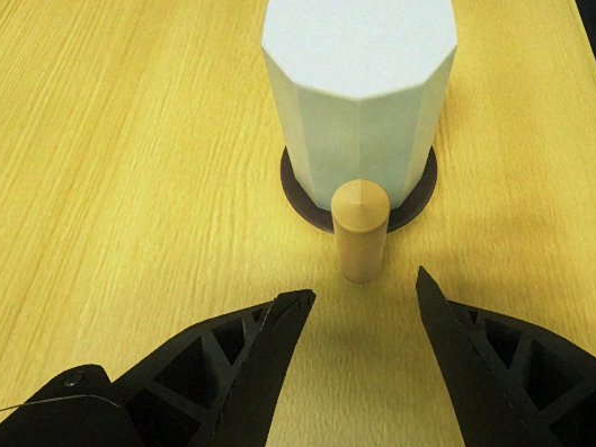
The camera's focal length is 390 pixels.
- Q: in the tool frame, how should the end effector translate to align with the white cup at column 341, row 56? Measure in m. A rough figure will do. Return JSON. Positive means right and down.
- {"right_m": -0.01, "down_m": -0.08}
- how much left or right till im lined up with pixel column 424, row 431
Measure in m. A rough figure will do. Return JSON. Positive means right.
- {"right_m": 0.03}
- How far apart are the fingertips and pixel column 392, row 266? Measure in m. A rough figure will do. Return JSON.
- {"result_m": 0.10}
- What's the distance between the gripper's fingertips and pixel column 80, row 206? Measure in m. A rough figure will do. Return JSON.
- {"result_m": 0.21}
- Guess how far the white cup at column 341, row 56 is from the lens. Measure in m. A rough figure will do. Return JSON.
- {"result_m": 0.15}
